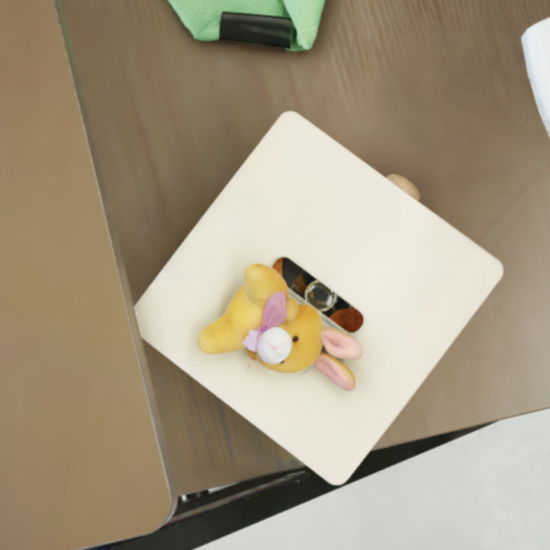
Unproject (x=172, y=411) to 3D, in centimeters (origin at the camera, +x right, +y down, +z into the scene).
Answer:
(-6.6, 8.9, 72.3)

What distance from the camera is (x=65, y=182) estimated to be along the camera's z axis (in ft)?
1.98

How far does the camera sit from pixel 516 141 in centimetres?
70.7

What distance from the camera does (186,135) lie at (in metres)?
0.73

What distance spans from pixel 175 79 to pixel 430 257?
233mm

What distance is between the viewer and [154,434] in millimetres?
590

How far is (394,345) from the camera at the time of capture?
598mm

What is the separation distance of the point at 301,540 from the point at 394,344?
870mm

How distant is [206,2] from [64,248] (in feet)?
0.72

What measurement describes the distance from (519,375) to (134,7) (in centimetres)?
34.7

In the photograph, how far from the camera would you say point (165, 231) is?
729 millimetres

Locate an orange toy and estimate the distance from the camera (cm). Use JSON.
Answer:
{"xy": [279, 325], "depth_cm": 57.4}

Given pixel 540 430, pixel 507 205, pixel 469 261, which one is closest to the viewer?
pixel 469 261

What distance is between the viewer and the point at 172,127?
0.73 metres

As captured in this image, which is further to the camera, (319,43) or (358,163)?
(319,43)

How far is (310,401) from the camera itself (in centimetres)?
60.0

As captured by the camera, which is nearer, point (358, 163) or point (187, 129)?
point (358, 163)

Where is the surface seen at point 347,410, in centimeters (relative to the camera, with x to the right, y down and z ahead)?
(3.9, 7.3, 59.8)
